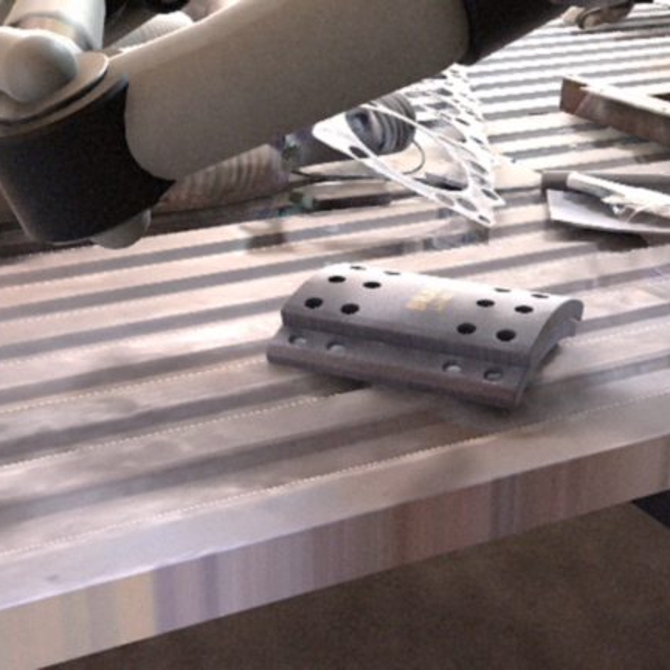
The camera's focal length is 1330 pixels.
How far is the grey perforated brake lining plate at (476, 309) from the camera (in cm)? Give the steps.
True size ≈ 20.2 cm
Opposite edges: (293, 293), (550, 333)
Size in pixels = √((550 − 293)² + (333 − 293)²) = 260 px
Distance from the camera = focal length × true size ÷ size in pixels = 1330 × 20.2 ÷ 260 = 103.3 cm
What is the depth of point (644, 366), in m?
1.022
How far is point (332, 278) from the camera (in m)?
1.057
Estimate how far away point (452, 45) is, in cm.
64.9
